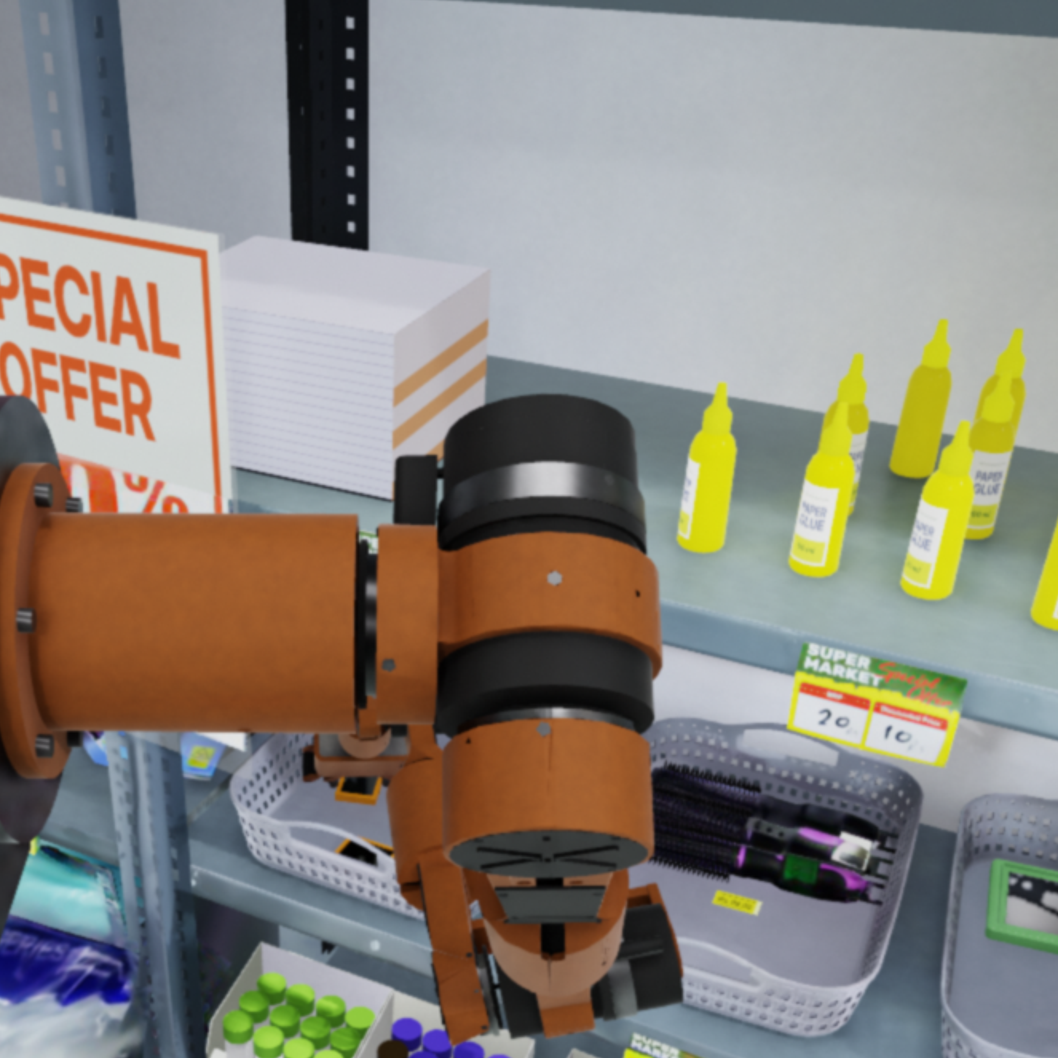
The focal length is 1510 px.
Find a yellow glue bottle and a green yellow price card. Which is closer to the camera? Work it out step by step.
Yellow glue bottle: at (932, 399), depth ≈ 113.6 cm
Green yellow price card: at (897, 699), depth ≈ 96.0 cm
Comparison: 96.0 < 113.6
Answer: green yellow price card
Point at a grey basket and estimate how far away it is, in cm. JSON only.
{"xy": [1028, 1009], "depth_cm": 122.0}
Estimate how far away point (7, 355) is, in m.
1.19
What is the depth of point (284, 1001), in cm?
163.1
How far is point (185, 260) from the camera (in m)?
1.05
